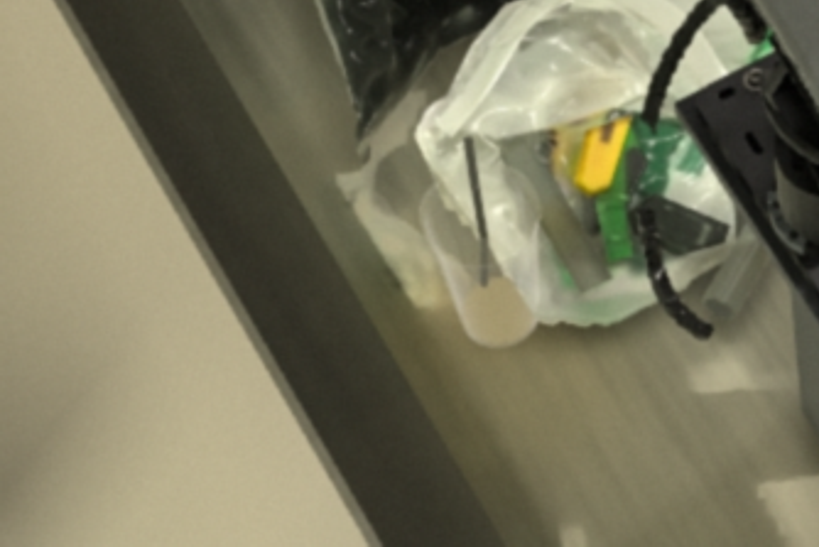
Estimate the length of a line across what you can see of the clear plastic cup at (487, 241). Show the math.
Physical size ≈ 6.1 cm
Edge pixels: (426, 241), (537, 241)
Size in the image = 537 - 426 = 111 px
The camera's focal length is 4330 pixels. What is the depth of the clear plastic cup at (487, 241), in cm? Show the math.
Depth = focal length · physical size / size in the image = 4330 · 6.1 / 111 = 238.0 cm
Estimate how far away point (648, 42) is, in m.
2.60
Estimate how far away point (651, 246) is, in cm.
225.4
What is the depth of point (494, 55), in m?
2.54
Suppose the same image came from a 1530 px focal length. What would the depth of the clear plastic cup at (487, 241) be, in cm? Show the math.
Depth = focal length · physical size / size in the image = 1530 · 6.1 / 111 = 84.1 cm
